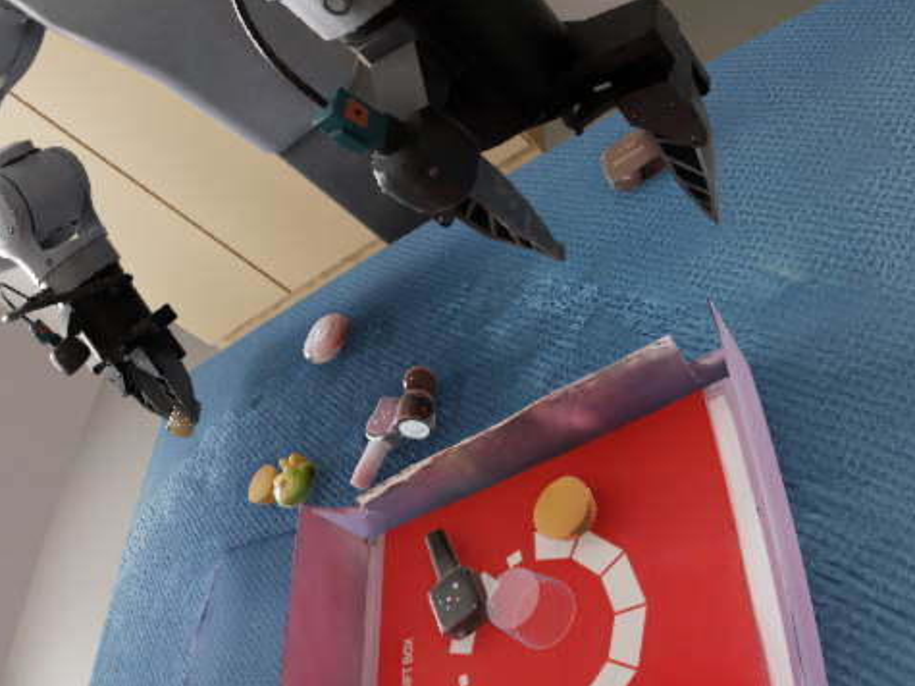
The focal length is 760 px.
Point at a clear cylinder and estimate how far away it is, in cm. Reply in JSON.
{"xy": [542, 609], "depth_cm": 39.5}
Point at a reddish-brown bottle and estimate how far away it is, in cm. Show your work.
Pixel: (417, 403)
Opposite edges: (414, 439), (417, 366)
Size in the image = √((417 - 414)² + (439 - 366)²) = 73 px
True size ≈ 5.9 cm
Depth = focal length × true size / size in the image = 760 × 5.9 / 73 = 61.4 cm
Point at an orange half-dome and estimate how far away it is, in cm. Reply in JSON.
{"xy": [565, 509], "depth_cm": 43.3}
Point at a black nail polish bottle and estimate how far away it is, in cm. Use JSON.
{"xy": [459, 606], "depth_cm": 45.0}
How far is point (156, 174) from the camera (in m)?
2.274
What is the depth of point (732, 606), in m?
0.343
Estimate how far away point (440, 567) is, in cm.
48.0
